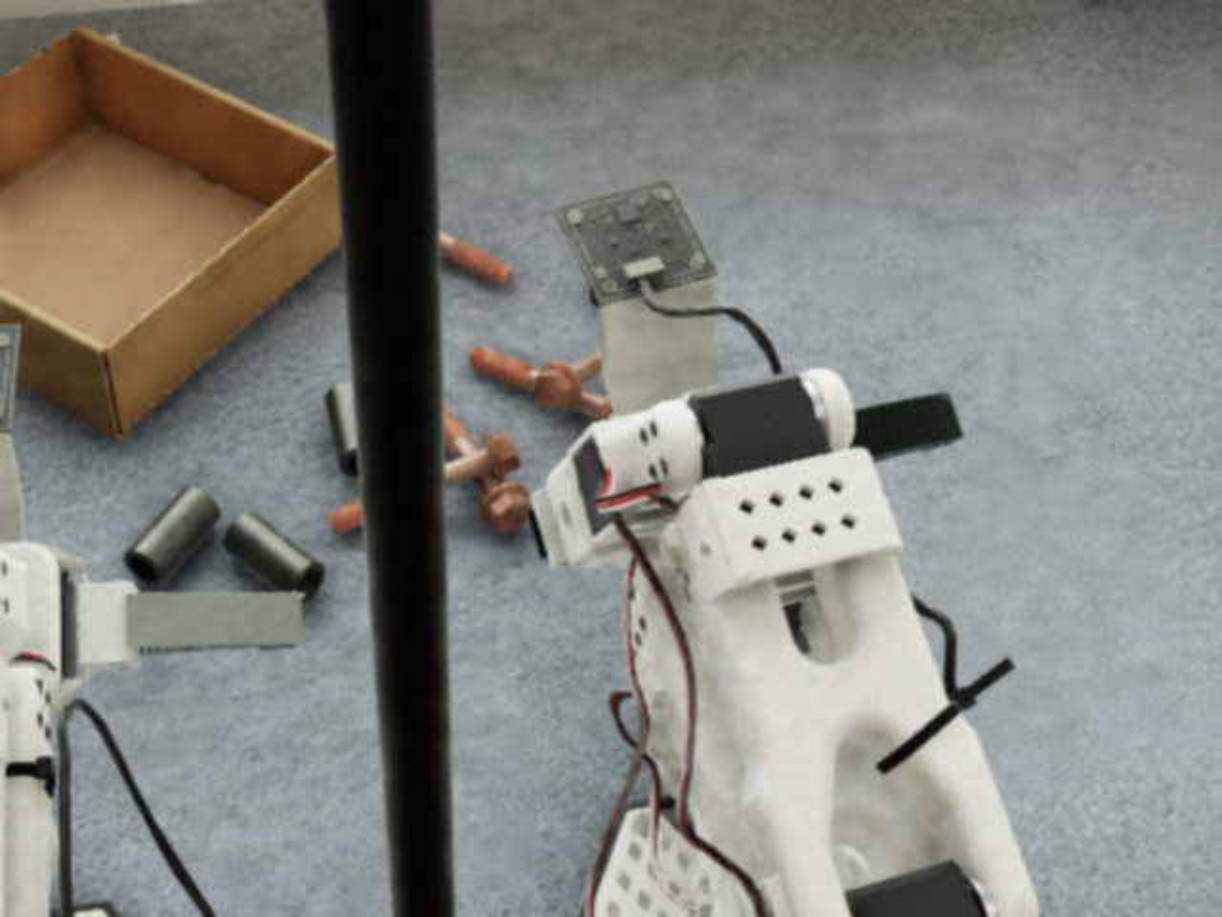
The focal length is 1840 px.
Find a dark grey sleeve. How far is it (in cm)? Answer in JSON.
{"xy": [159, 549], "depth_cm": 65.8}
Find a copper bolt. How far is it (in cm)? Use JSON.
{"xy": [474, 465], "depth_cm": 68.8}
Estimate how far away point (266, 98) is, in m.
0.862
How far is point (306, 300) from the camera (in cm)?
77.2
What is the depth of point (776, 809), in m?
0.445
